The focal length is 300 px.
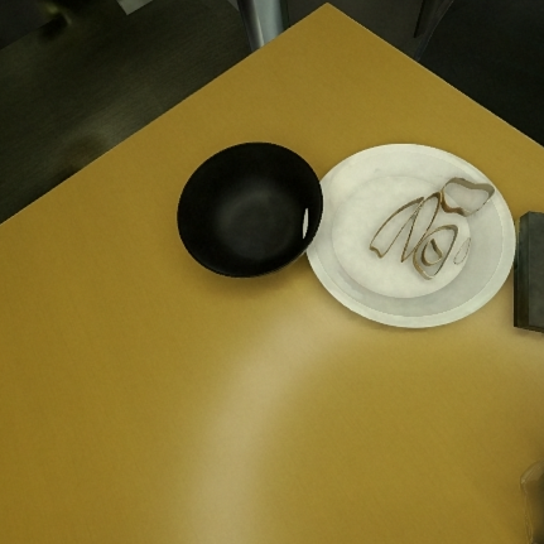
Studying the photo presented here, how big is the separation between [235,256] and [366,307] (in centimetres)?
17.1

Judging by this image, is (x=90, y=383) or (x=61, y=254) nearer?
(x=90, y=383)

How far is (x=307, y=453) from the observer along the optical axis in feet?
1.08

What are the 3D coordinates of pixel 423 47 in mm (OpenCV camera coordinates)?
(238, -357, 430)

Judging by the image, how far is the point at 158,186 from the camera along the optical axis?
45.0 centimetres

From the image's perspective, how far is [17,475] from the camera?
1.244 ft

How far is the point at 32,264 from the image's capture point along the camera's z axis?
45.5 centimetres

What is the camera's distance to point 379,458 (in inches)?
12.40

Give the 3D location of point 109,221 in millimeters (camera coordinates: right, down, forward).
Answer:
(-247, -82, 449)

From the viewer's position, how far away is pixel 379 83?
42.4 centimetres

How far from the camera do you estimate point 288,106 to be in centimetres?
44.4

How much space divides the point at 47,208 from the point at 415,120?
58.3 cm

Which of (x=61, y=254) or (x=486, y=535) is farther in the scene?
(x=61, y=254)

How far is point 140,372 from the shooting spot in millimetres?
382

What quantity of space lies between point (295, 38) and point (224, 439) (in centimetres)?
61.1

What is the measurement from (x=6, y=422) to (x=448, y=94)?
0.73 meters

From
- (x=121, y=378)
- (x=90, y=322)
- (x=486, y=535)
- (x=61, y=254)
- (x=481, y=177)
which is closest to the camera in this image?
(x=486, y=535)
